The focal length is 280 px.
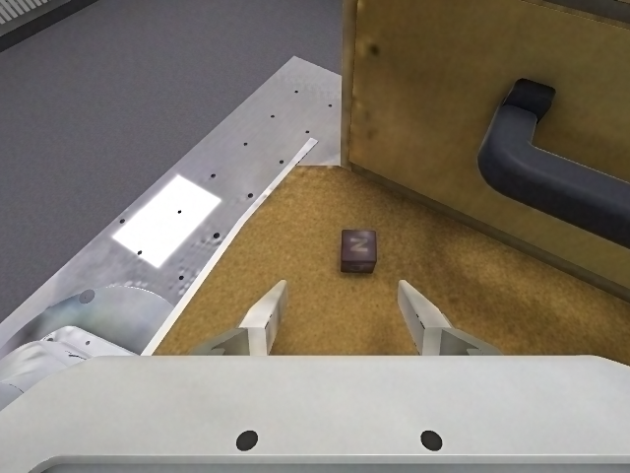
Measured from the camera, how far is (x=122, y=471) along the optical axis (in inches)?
2.75

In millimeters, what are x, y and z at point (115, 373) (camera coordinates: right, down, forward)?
(-64, 45, 98)

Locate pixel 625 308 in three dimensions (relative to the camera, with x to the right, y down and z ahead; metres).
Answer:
(0.285, 0.066, 0.236)

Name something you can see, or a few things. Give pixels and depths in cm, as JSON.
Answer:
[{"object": "purple block", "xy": [362, 250], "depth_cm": 24.7}]

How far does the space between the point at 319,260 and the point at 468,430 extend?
215mm

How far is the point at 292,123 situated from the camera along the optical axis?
65.4cm

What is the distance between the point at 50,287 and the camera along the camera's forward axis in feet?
1.692

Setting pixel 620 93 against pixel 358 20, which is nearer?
pixel 620 93

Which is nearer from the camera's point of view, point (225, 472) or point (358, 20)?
point (225, 472)

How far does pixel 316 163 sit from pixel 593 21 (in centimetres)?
49.2

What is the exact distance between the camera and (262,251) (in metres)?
0.289

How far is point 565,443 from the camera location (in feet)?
0.211

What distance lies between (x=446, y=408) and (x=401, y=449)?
1.9 cm

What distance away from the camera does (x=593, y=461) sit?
0.202ft

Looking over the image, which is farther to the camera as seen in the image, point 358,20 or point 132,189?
point 132,189

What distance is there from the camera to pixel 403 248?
0.279 m

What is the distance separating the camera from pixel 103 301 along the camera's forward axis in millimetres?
482

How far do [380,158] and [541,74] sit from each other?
0.481 ft
